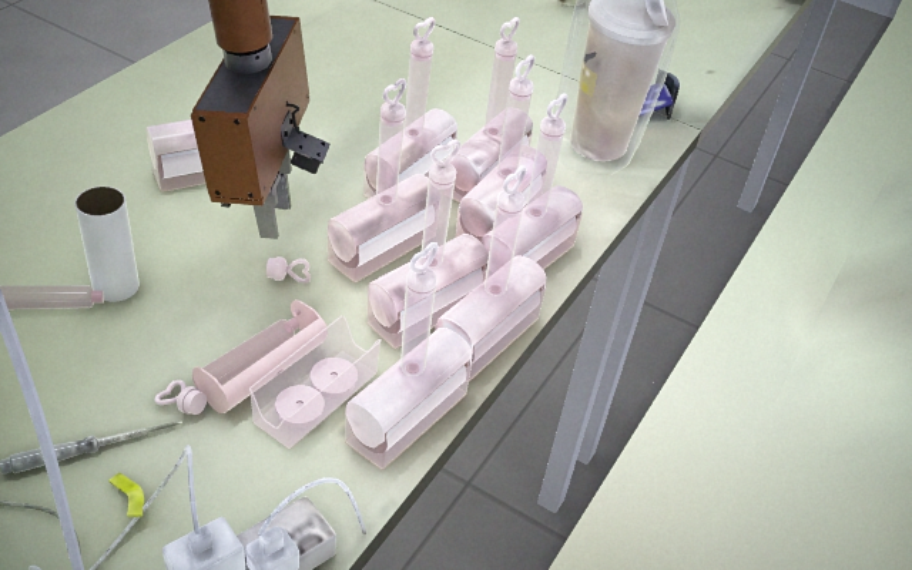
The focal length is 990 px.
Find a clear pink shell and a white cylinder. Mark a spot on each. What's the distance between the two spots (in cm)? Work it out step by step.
Clear pink shell: at (291, 428), depth ≈ 78.0 cm
White cylinder: at (103, 260), depth ≈ 86.2 cm
Difference in the image plane ≈ 22.2 cm
Depth difference = 86.2 − 78.0 = 8.2 cm
Total distance = √(difference in the image plane² + depth difference²) = √(22.2² + 8.2²) = 23.7 cm
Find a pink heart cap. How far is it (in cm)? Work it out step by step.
Position in the image: (275, 265)
Opposite edges: (266, 267), (308, 270)
Size in pixels = √((308 − 266)² + (270 − 267)²) = 42 px
Physical size ≈ 3.9 cm
Distance from the camera = focal length × physical size / size in pixels = 990 × 3.9 / 42 = 91.9 cm
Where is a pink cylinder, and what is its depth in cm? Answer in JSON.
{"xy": [550, 238], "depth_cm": 95.7}
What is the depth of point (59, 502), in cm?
38.1
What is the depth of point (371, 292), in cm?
87.6
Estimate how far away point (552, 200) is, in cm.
97.0
